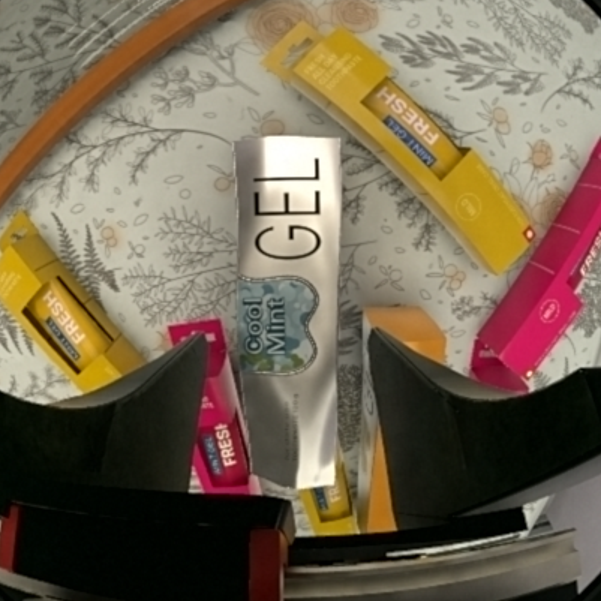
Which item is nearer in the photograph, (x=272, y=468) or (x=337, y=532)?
(x=272, y=468)

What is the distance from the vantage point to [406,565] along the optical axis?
30 millimetres

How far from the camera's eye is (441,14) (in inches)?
6.86

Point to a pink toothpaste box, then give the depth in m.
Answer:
[525,318], 0.204 m

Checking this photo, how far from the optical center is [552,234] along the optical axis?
211 millimetres

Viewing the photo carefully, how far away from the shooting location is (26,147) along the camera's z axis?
0.557 feet

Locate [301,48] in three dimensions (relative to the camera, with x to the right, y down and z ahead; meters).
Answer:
(0.003, -0.144, 0.183)

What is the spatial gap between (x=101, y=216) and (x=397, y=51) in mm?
201

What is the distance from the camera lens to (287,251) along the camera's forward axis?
174 mm

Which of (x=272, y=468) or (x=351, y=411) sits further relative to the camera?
(x=351, y=411)

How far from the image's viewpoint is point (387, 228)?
0.722 ft

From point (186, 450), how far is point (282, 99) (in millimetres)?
183

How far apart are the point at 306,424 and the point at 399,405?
86 mm

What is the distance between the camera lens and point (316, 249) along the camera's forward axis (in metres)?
0.17

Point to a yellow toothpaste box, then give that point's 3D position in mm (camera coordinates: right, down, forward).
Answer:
(492,225), at (102, -44, 185)

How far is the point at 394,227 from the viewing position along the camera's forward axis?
0.22 meters

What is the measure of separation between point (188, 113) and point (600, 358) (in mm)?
360

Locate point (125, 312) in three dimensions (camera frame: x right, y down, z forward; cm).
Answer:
(-11.5, 0.5, 23.2)

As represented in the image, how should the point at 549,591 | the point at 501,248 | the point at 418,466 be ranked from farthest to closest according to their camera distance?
the point at 501,248
the point at 418,466
the point at 549,591
